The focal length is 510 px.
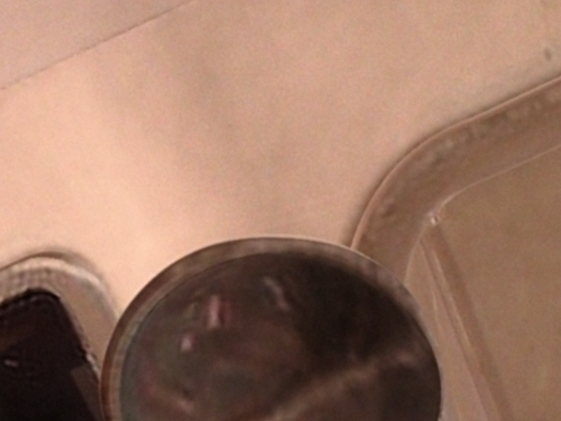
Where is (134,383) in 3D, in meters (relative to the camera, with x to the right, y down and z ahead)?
(-0.016, 0.019, 0.055)

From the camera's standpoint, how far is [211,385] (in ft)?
0.213

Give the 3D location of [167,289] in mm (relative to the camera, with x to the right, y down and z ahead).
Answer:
(-11, 8, 49)

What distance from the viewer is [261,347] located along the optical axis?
0.067 meters

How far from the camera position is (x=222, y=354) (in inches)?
2.59

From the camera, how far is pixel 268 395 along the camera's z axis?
66 mm

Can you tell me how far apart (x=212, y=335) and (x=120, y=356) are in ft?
0.052

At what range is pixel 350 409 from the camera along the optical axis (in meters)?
0.063

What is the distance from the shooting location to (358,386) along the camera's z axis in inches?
2.48

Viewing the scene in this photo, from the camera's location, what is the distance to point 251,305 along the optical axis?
0.064 m

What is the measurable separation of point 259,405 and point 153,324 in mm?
21

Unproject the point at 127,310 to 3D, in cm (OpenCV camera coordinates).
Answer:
(-1.5, 1.0, 5.0)

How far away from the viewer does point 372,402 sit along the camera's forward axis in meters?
0.061

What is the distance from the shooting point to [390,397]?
60mm

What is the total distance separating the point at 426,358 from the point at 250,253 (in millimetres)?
23

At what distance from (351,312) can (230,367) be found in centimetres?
1.8
